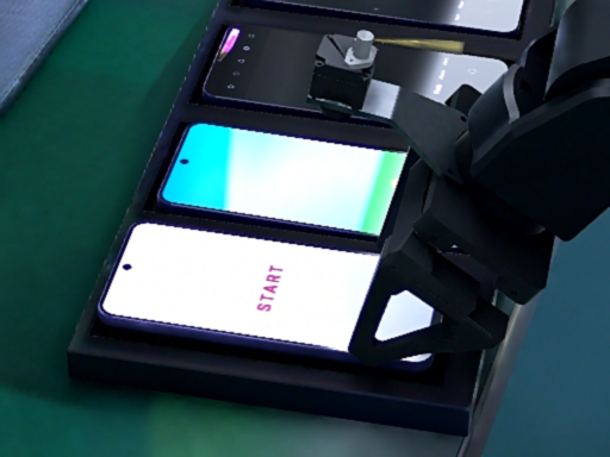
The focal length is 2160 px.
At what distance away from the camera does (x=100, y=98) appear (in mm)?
1228

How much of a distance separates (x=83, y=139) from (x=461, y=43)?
8.82 inches

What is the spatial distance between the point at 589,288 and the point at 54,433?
1315mm

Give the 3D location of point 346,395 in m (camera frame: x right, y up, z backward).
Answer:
(0.019, -0.079, -1.014)

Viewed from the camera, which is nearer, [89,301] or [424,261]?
[424,261]

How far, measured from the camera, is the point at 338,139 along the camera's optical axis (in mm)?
1166

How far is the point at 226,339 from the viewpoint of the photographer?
1.029 metres

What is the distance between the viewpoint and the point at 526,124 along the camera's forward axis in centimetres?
91.6

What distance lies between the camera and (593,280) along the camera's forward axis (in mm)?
2272

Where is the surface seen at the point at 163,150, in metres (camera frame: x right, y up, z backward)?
(-0.076, 0.042, -1.157)

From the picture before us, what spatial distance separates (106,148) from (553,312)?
111.1 cm

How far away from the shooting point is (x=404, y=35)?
4.090ft

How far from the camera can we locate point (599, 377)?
215.4 centimetres

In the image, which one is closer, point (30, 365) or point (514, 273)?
point (514, 273)

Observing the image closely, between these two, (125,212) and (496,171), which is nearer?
(496,171)

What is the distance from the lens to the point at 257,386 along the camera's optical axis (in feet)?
3.351

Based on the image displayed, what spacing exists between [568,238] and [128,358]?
0.732ft
